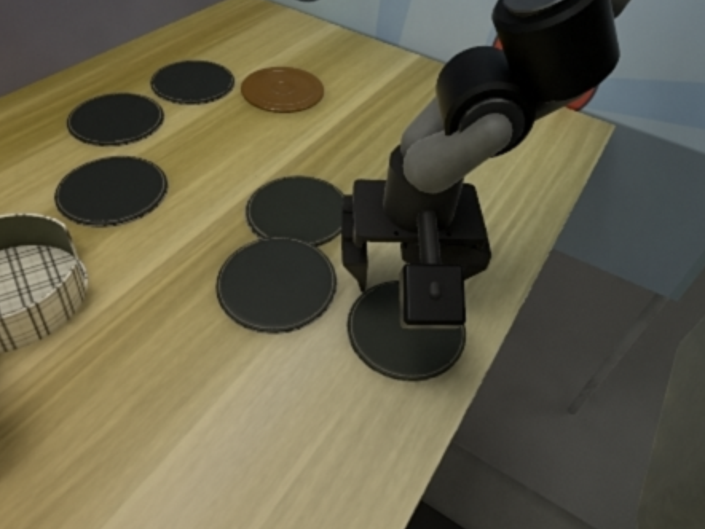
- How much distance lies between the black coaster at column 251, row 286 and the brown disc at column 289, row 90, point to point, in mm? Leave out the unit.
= 329
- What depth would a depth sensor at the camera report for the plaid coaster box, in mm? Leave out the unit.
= 472
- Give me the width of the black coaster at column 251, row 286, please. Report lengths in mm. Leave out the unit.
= 106
